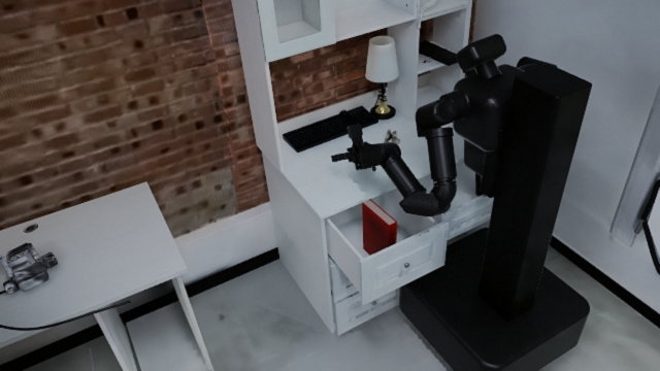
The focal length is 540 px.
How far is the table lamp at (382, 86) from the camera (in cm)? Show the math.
Actual size ≈ 38.8 cm
Edge pixels: (382, 36), (382, 119)
Size in the image = 119 - 36 = 83 px
Depth = focal length · actual size / size in the image = 540 · 38.8 / 83 = 252.4 cm
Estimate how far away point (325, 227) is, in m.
2.18
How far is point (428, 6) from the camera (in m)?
2.32
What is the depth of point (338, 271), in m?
2.26
